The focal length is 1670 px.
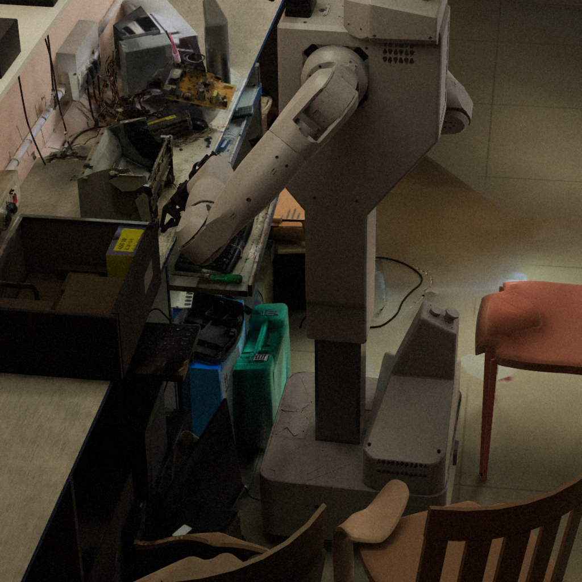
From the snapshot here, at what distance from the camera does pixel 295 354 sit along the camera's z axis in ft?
17.385

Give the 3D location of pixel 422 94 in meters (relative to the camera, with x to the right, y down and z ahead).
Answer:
(0.305, -0.458, 3.892)

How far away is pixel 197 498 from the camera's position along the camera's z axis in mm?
4381

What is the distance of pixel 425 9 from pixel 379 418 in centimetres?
113.6

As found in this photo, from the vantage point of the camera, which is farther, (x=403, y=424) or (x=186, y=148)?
(x=186, y=148)

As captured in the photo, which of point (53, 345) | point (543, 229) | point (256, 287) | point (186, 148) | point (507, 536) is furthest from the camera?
point (543, 229)

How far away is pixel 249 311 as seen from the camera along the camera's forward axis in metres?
5.061

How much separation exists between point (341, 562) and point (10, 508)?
0.965 m

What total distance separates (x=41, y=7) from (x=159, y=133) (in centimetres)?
66.1

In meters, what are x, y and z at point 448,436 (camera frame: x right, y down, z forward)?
(0.410, 0.377, 4.347)

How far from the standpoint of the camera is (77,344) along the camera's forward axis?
148.22 inches

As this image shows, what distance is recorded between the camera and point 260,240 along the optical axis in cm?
447.3

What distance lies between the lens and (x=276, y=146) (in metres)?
3.753

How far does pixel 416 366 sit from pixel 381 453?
0.817 feet

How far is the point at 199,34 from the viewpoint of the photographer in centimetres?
539.4

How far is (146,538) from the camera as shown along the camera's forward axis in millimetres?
4062

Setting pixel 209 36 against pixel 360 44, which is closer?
pixel 360 44
